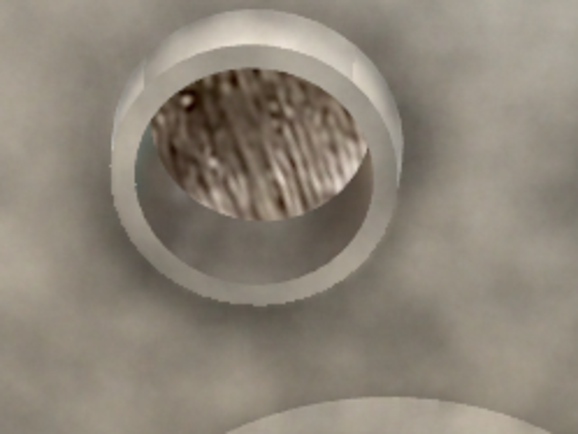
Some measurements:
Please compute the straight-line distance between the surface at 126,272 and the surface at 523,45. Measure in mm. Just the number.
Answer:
31
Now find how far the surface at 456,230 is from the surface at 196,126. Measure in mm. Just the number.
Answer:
549
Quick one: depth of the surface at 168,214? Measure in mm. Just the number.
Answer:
103
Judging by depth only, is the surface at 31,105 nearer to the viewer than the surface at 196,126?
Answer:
Yes
